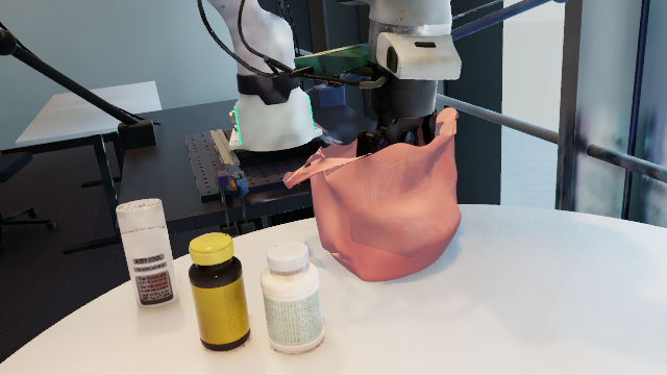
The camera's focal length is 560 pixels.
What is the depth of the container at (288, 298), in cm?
53.0
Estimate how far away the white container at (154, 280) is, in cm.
58.5
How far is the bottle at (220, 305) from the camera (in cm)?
51.7
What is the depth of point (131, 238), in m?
0.587
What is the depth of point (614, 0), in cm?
133.0
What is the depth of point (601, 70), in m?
1.380
